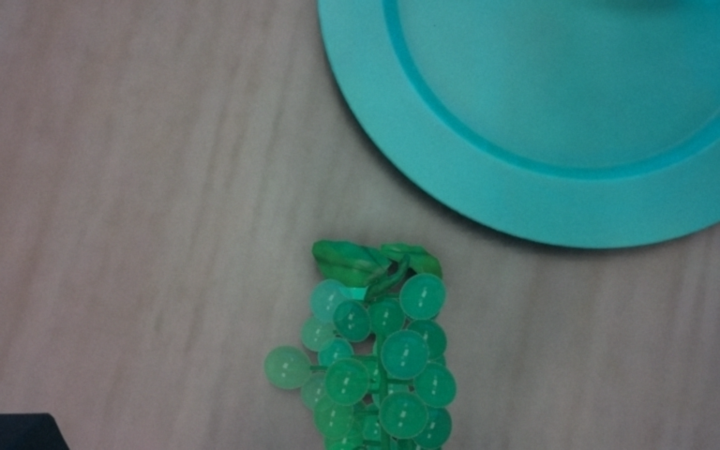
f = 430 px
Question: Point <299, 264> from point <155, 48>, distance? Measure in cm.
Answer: 12.9 cm

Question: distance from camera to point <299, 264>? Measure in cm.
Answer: 20.0 cm

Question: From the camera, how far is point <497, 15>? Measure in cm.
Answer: 20.4 cm

